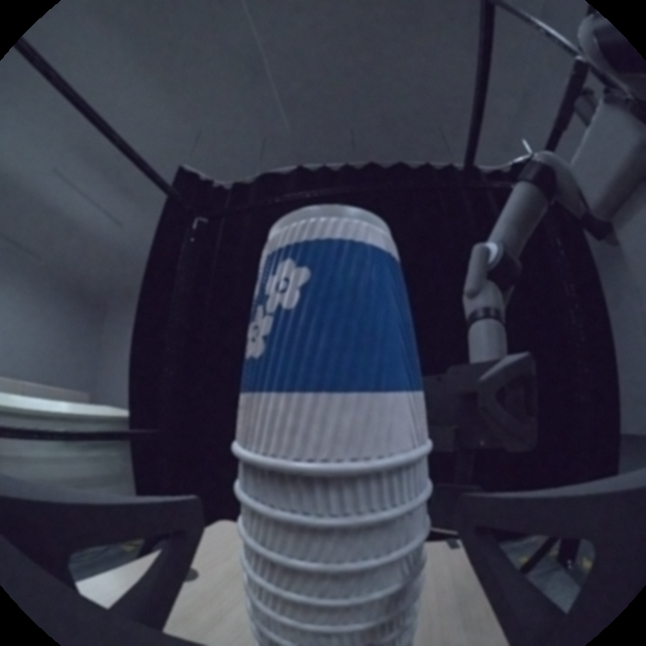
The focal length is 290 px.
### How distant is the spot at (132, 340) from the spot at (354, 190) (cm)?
147.8 cm.

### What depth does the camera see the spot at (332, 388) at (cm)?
7.9 cm.

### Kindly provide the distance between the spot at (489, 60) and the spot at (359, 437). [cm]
121.7 cm.

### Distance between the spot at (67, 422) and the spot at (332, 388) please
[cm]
169.6 cm.

